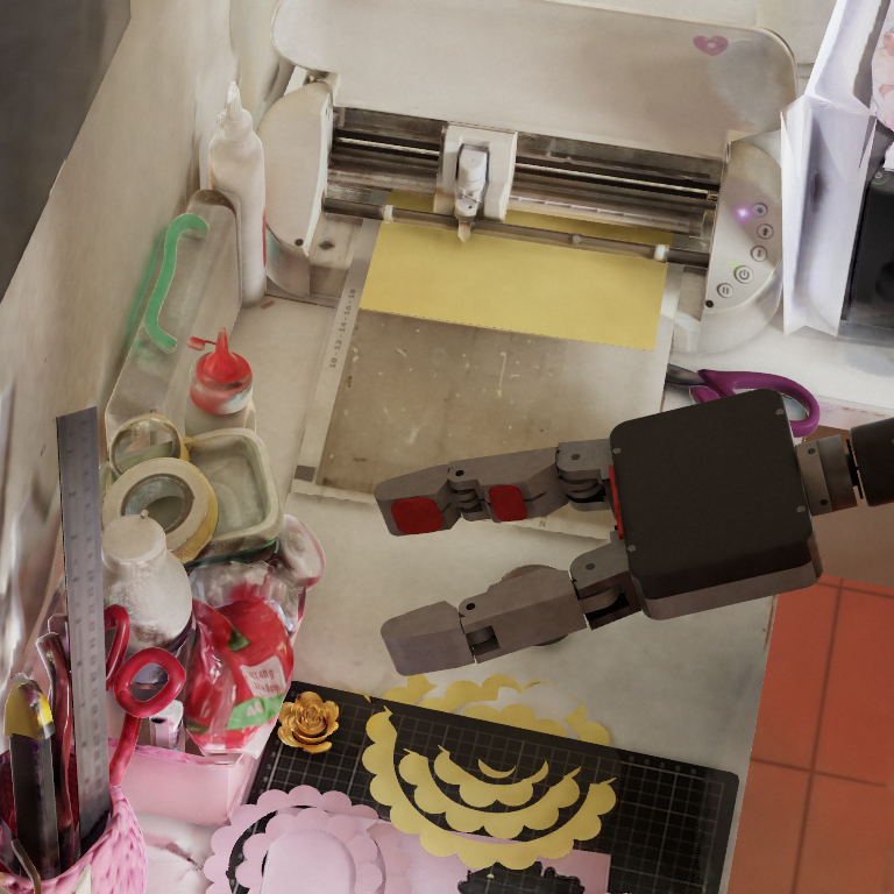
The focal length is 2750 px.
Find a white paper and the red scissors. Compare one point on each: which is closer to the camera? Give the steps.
White paper: at (828, 194), depth ≈ 198.3 cm
Red scissors: at (135, 664), depth ≈ 166.4 cm
Compare the depths: 166.4 < 198.3
Closer: red scissors
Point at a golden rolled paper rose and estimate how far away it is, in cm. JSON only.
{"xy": [314, 716], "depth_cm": 179.8}
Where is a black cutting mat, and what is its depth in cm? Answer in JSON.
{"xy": [688, 803], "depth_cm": 177.4}
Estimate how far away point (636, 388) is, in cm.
198.9
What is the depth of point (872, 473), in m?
1.676
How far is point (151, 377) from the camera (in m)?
1.871
